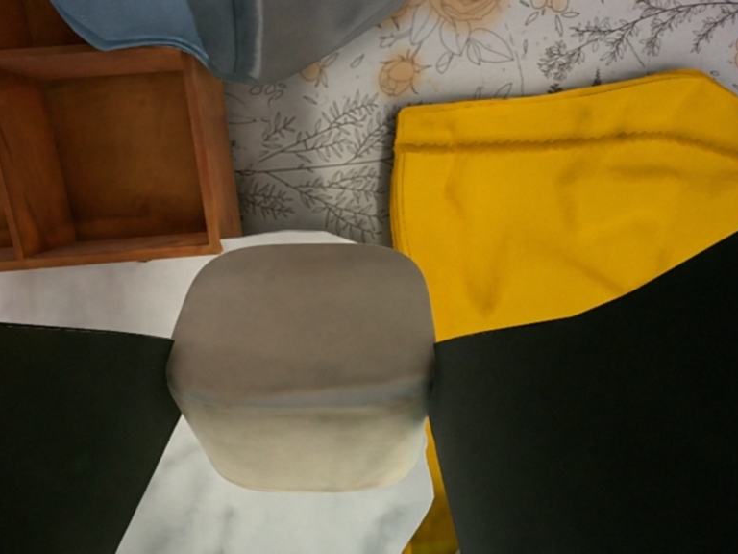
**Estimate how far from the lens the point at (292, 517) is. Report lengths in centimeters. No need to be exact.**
27

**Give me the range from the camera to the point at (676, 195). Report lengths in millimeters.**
243

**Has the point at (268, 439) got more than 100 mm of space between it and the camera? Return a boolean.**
False

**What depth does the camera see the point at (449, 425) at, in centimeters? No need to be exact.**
8

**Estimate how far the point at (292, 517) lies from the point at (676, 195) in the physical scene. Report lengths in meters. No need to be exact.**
0.28

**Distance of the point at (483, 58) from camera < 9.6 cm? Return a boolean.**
False

